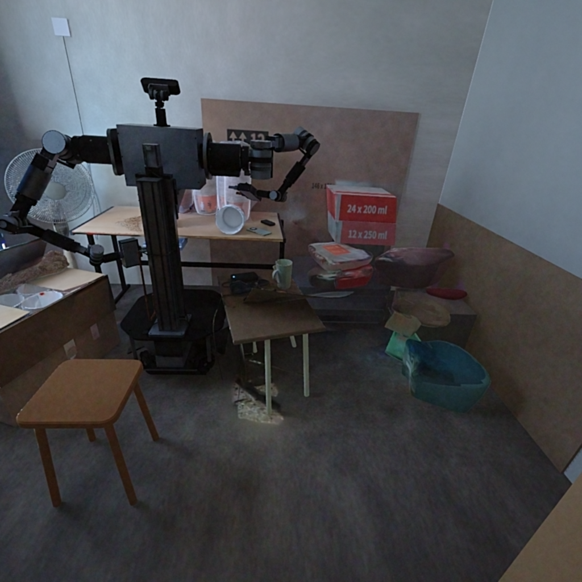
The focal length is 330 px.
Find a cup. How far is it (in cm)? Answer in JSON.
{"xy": [283, 264], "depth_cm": 182.2}
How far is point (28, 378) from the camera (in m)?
1.50
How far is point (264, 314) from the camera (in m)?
1.58
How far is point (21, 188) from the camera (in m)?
1.38
